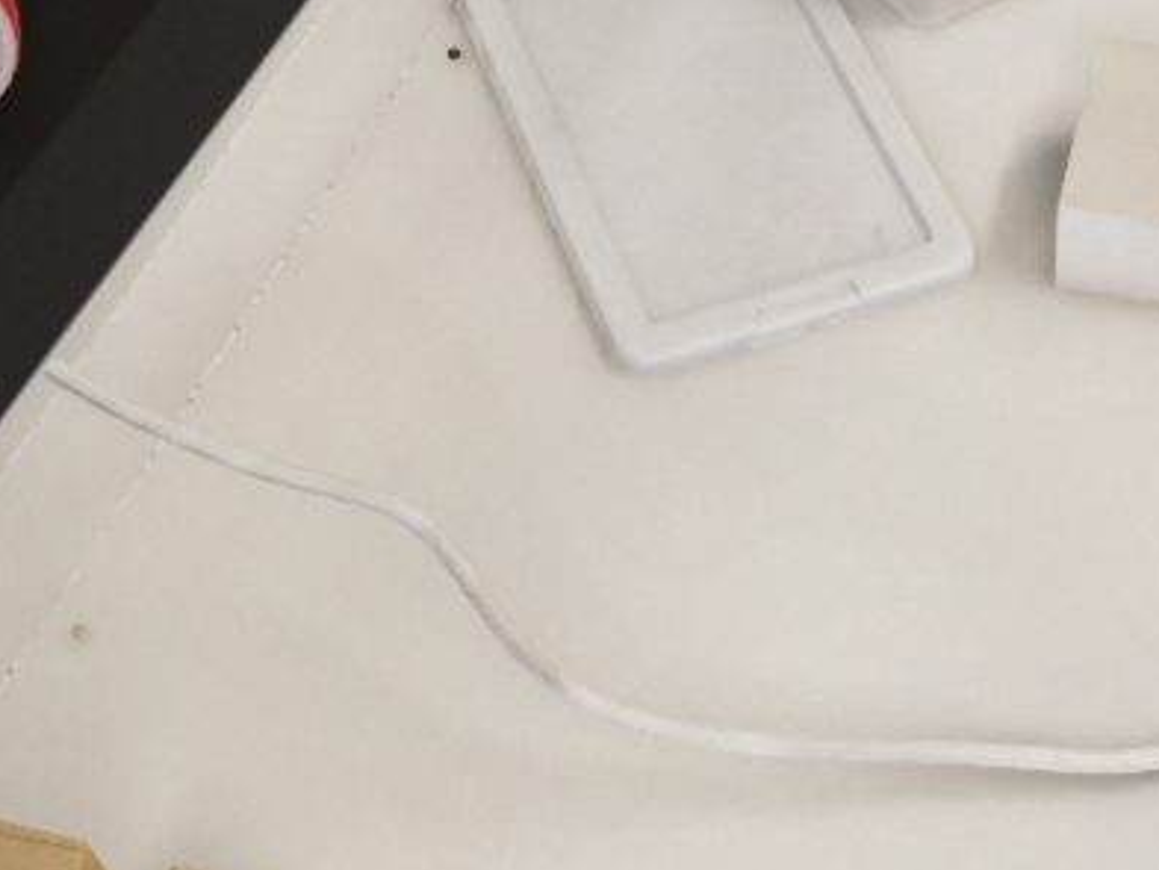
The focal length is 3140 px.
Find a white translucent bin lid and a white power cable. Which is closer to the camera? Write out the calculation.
White translucent bin lid: at (667, 193), depth ~ 172.7 cm
White power cable: at (1074, 756), depth ~ 146.2 cm
Depths: 146.2 < 172.7
Closer: white power cable
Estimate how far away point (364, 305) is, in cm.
168.9
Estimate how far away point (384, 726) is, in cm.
150.8
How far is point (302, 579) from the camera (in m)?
1.568
